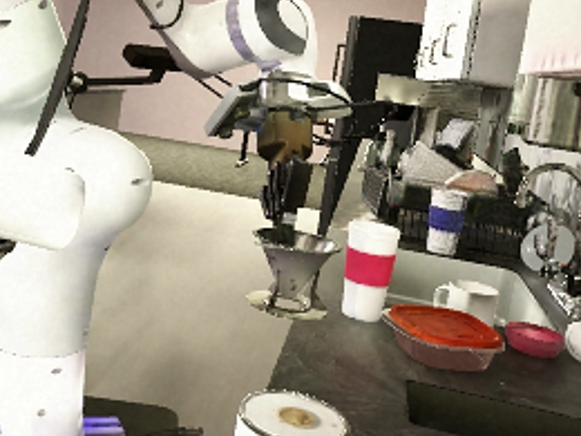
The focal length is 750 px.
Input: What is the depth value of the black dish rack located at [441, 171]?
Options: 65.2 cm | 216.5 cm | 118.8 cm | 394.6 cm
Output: 216.5 cm
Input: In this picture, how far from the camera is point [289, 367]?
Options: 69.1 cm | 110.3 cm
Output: 110.3 cm
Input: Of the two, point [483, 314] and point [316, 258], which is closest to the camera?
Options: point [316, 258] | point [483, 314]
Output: point [316, 258]
